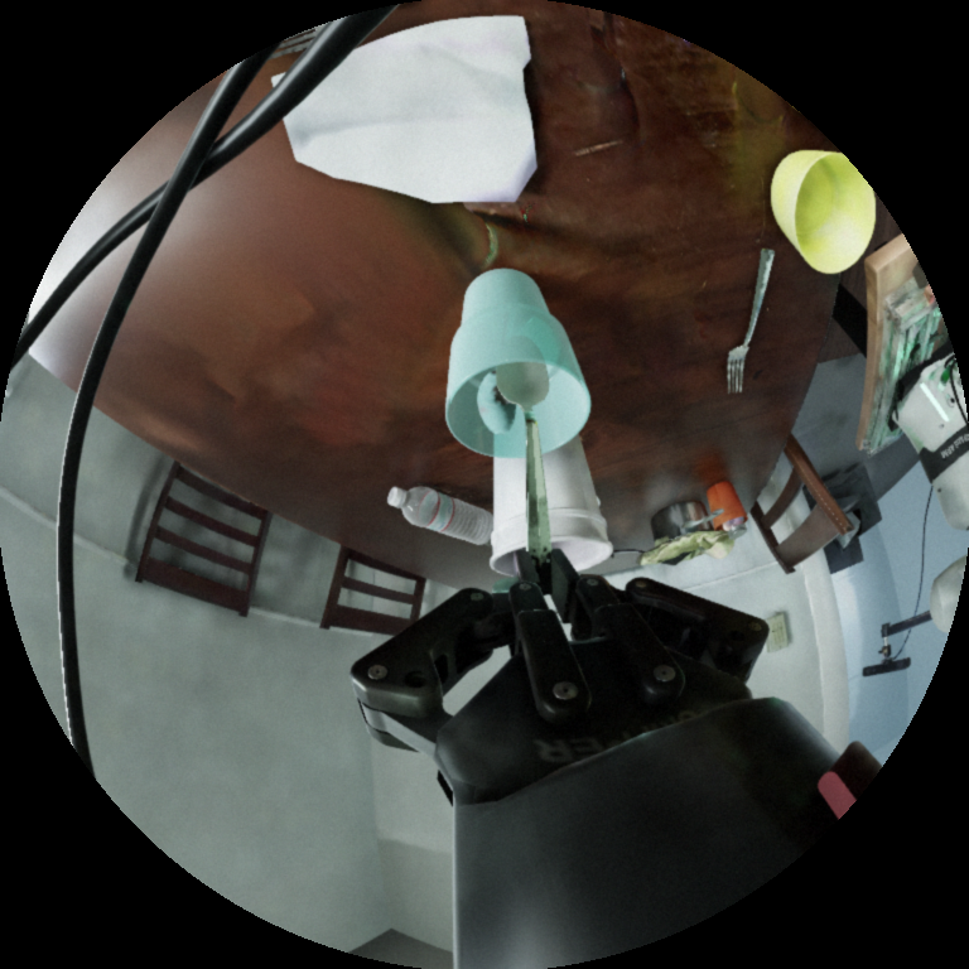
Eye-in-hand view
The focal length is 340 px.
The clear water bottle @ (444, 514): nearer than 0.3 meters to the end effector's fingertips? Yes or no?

no

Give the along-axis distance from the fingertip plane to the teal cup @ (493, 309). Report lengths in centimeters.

~5.1 centimeters

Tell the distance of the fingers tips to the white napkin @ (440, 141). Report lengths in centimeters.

~27.6 centimeters

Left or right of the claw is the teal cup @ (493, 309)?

left

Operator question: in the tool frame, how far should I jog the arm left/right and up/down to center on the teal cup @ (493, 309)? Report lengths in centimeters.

left 1.8 centimeters / up 14.0 centimeters

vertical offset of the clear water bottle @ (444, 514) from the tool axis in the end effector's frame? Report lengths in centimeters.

down 7.8 centimeters

